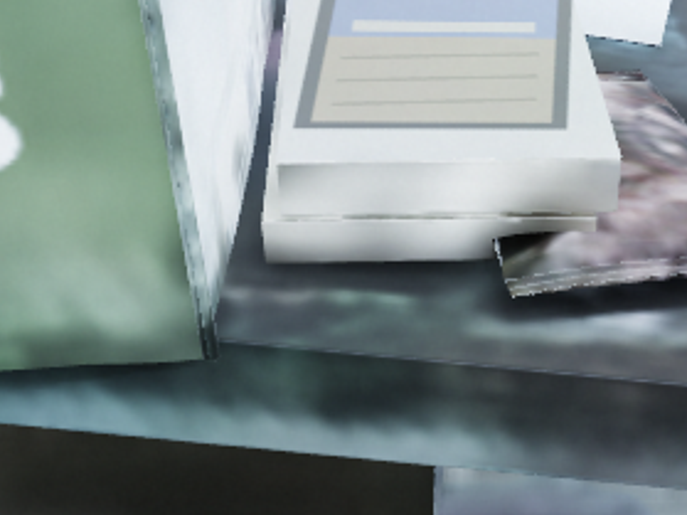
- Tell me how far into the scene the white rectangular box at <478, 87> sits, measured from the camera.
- 55.3cm.
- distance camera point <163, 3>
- 45.7cm.
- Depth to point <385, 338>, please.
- 50.3cm.
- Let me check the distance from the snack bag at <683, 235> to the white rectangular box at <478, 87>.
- 10.0cm.
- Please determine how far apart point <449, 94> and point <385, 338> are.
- 10.7cm.
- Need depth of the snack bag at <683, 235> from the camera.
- 52.5cm.
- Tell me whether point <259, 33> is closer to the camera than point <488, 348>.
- No.
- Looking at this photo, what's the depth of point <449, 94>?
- 54.9cm.
